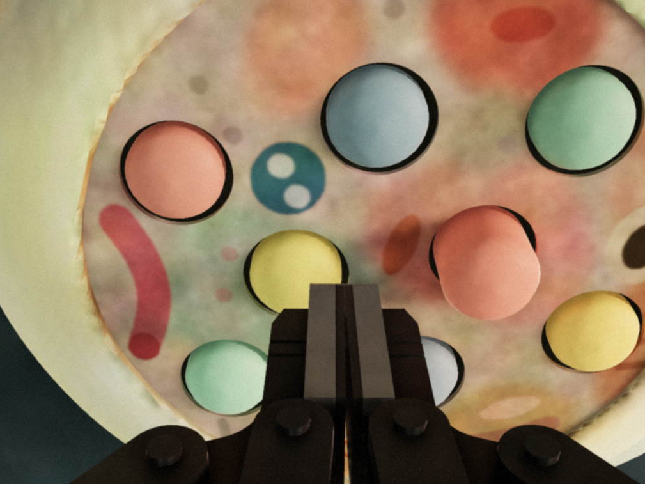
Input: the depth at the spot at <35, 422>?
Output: 10.3 inches.
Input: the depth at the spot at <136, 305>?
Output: 7.0 inches.
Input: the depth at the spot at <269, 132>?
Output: 6.2 inches.
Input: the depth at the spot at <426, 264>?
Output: 6.8 inches.
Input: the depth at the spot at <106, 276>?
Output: 6.9 inches.
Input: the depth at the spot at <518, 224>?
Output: 6.6 inches.
